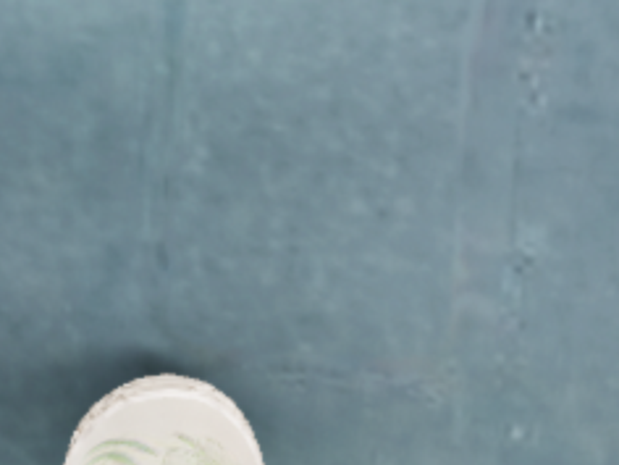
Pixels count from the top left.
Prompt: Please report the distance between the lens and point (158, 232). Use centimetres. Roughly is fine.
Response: ~23 centimetres.

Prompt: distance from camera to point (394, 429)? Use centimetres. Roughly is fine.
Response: ~26 centimetres.

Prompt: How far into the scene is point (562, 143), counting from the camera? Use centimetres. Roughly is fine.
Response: ~27 centimetres.

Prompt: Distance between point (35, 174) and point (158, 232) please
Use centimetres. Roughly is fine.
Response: ~5 centimetres.

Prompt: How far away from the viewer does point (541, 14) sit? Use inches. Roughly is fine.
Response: ~10 inches.

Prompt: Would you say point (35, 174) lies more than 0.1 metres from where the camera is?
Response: Yes.

